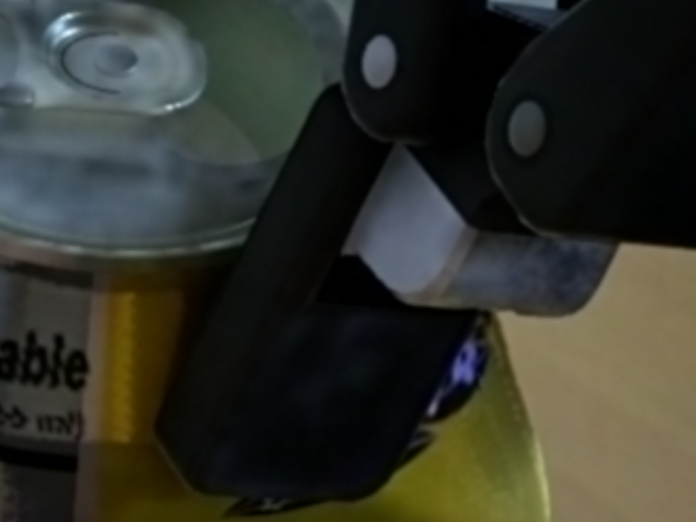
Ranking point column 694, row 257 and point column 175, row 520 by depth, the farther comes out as point column 694, row 257.
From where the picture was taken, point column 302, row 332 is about 32 centimetres away.
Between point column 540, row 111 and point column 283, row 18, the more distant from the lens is point column 283, row 18.
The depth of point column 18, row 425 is 33 centimetres.
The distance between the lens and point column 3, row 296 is 32 centimetres.
